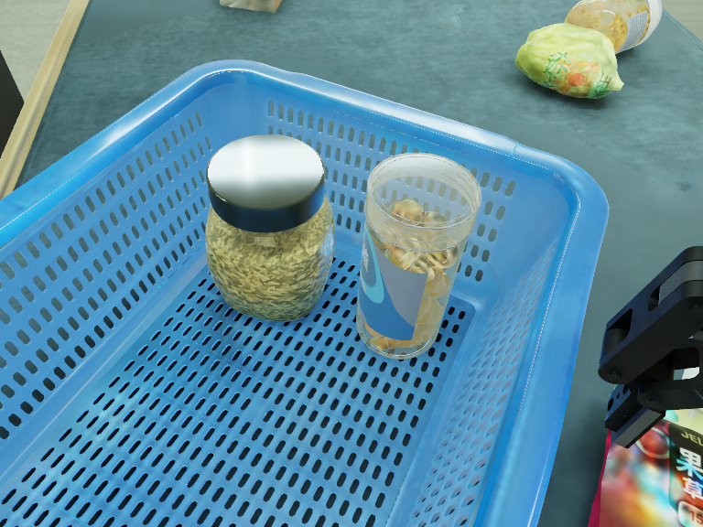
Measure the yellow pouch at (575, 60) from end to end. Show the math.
Actual size ≈ 9.3 cm
Endpoints: (521, 47), (616, 71)
Size in pixels = √((616 − 521)² + (71 − 47)²) = 98 px
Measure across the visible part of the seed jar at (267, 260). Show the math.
Actual size ≈ 7.5 cm
Endpoints: (207, 265), (333, 255)
Size in pixels = √((333 − 207)² + (265 − 255)²) = 126 px
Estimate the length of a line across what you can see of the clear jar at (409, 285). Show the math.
Actual size ≈ 5.0 cm
Endpoints: (359, 275), (449, 294)
Size in pixels = √((449 − 359)² + (294 − 275)²) = 92 px
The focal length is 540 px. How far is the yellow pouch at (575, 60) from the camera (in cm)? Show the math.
Depth = focal length × actual size / size in pixels = 540 × 9.3 / 98 = 51.2 cm
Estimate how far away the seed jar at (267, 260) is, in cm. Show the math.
Depth = focal length × actual size / size in pixels = 540 × 7.5 / 126 = 32.1 cm
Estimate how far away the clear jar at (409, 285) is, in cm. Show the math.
Depth = focal length × actual size / size in pixels = 540 × 5.0 / 92 = 29.3 cm
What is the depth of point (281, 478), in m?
0.281
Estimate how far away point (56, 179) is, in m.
0.273
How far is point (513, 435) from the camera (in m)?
0.198
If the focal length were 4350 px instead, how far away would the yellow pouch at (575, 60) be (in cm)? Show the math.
Depth = focal length × actual size / size in pixels = 4350 × 9.3 / 98 = 412.8 cm
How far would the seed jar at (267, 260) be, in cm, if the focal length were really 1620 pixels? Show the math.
Depth = focal length × actual size / size in pixels = 1620 × 7.5 / 126 = 96.4 cm
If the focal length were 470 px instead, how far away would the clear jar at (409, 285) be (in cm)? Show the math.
Depth = focal length × actual size / size in pixels = 470 × 5.0 / 92 = 25.5 cm
